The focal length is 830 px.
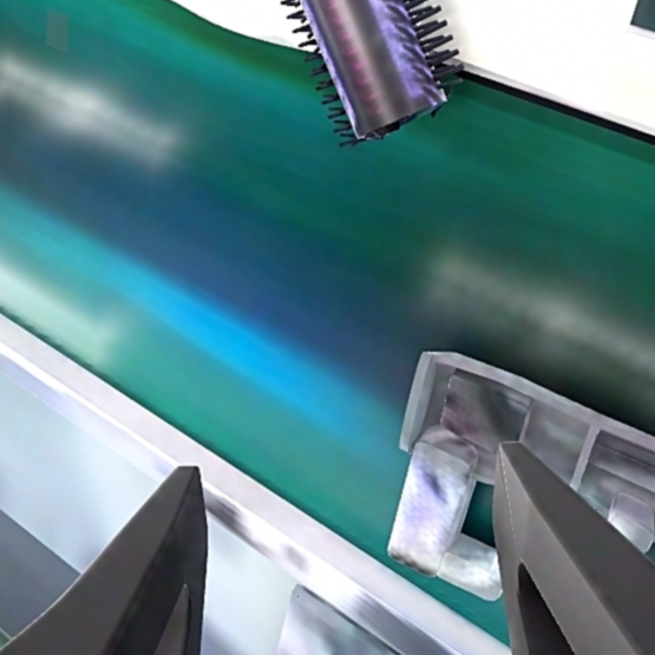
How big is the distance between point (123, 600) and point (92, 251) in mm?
755

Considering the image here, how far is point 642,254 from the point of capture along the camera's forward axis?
1.684ft

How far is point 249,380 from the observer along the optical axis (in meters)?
0.75

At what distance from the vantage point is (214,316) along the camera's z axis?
0.74m

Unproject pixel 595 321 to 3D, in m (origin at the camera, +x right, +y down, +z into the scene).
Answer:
(0.175, -0.005, 0.549)

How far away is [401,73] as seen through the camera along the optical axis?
0.45 meters

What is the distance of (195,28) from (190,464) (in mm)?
406

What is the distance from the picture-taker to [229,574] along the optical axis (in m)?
0.83

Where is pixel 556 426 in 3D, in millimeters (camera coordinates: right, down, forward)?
(156, 67, 580)

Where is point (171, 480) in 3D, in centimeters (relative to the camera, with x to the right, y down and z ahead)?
(-2.0, 1.9, 10.5)

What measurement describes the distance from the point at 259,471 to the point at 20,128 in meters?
0.40

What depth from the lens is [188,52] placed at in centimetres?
63.5

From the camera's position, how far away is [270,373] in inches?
28.81

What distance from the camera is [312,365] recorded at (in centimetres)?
70.1

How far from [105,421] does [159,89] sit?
1.149 ft

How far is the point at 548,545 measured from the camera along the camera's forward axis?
0.09 meters

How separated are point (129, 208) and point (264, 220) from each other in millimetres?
155
